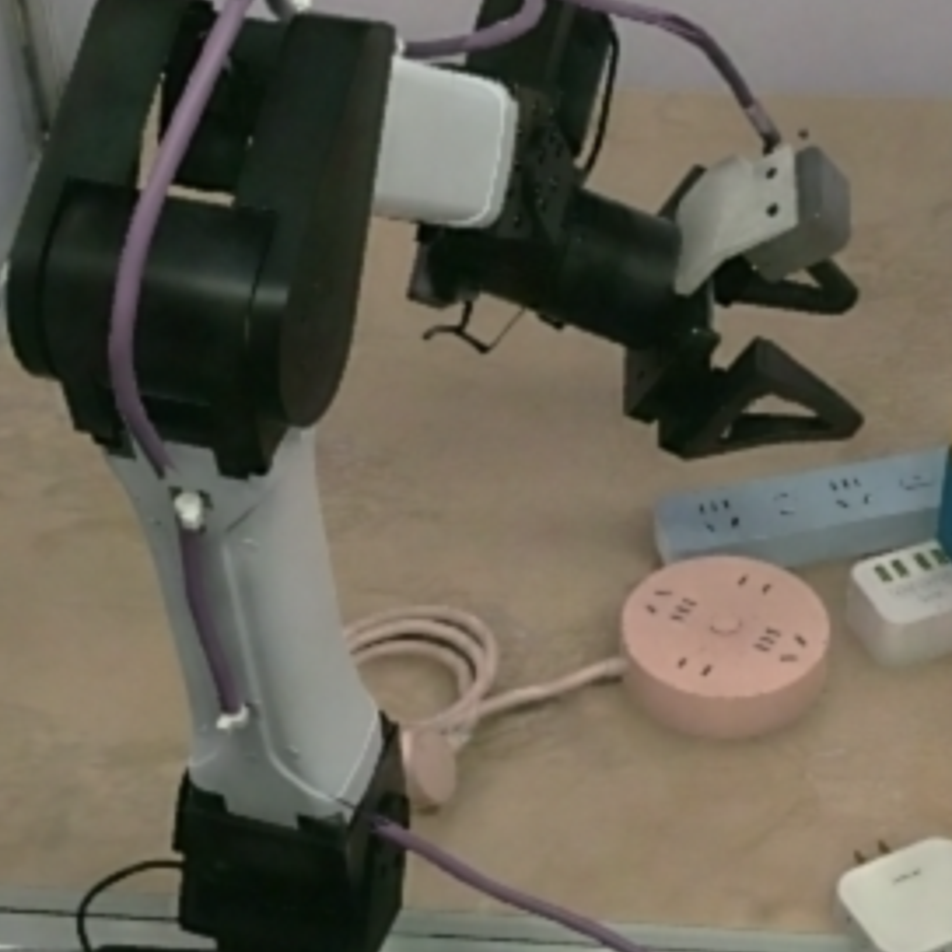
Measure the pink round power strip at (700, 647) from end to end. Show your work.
Physical span ≈ 9.9 cm
Edge pixels: (619, 647), (826, 647)
Apparent span = 826 - 619 = 207 px
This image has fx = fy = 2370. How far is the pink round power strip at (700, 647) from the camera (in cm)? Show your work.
Depth = focal length * physical span / apparent span = 2370 * 9.9 / 207 = 113.3 cm
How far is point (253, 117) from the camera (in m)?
0.738
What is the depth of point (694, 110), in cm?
152.8
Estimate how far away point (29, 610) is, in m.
1.215
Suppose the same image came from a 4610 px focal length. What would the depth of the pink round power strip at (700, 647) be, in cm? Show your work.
Depth = focal length * physical span / apparent span = 4610 * 9.9 / 207 = 220.5 cm
